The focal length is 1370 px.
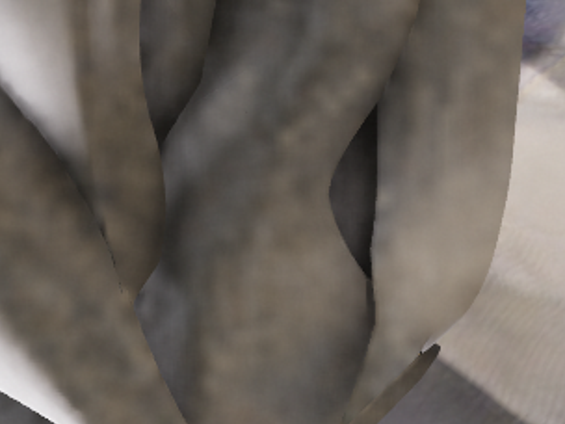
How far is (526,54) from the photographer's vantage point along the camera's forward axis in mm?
328

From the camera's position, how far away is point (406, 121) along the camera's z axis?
22.6cm

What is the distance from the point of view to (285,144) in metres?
0.22

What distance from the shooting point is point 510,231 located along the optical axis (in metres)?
0.34

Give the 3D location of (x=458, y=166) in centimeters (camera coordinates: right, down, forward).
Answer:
(2.9, -0.7, 22.6)

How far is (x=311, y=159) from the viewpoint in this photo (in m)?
0.23

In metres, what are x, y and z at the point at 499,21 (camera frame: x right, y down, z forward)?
(0.036, -0.032, 0.230)

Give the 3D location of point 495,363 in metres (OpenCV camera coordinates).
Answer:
(0.054, 0.038, 0.348)

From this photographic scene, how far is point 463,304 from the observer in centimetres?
22.0

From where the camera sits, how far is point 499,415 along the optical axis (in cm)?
35.1

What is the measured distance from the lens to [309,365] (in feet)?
0.70

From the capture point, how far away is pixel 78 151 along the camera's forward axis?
0.21 metres
